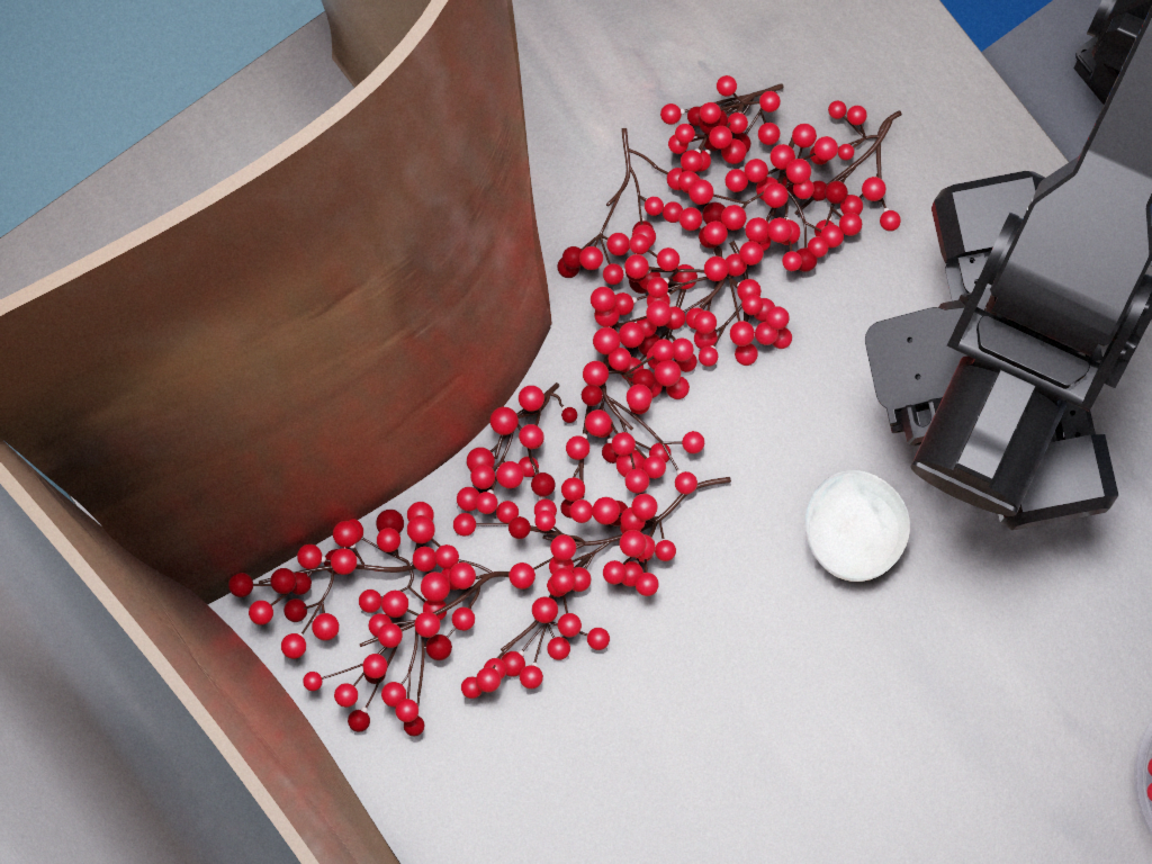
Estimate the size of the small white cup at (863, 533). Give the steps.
True size ≈ 6.1 cm
Opposite edges: (817, 487), (894, 563)
Size in pixels = √((894 − 817)² + (563 − 487)²) = 108 px
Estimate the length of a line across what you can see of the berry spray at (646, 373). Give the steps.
True size ≈ 10.8 cm
Opposite edges: (628, 489), (659, 300)
Size in pixels = √((659 − 628)² + (489 − 300)²) = 192 px
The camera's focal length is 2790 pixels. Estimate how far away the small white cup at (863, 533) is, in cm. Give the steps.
Depth = focal length × true size / size in pixels = 2790 × 6.1 / 108 = 157.6 cm
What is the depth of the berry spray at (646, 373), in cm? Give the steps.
Depth = focal length × true size / size in pixels = 2790 × 10.8 / 192 = 156.9 cm
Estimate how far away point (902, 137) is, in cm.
165.2
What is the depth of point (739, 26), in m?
1.668
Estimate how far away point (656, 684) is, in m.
1.592
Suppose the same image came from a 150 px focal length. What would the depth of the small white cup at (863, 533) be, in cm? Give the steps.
Depth = focal length × true size / size in pixels = 150 × 6.1 / 108 = 8.5 cm
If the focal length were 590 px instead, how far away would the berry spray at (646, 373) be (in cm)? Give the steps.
Depth = focal length × true size / size in pixels = 590 × 10.8 / 192 = 33.2 cm
